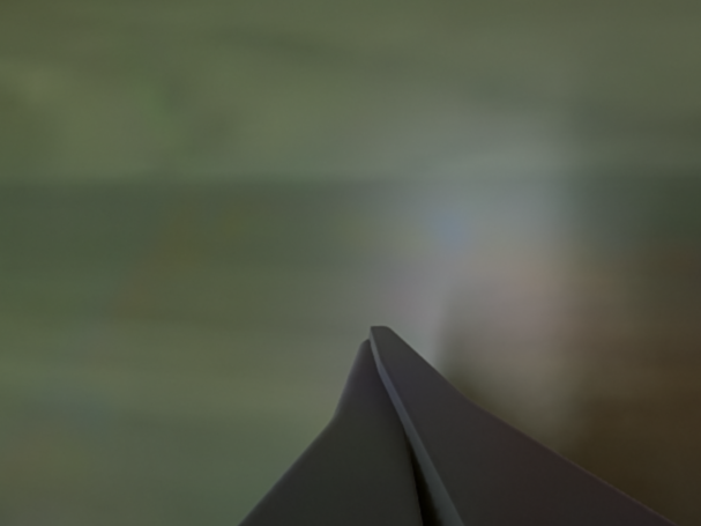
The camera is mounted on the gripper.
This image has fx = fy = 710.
In the tool frame, the up-or-down offset from the tool line to the surface at 307,4 is 0.037 m up.
With respect to the fingers, the surface at 307,4 is located on the left.
To line up with the surface at 692,139, the gripper must shift right.
The fingertips would draw level with the surface at 692,139 after a forward move of 0.060 m.
In the gripper's forward direction, the gap from the tips to the surface at 307,4 measures 0.110 m.
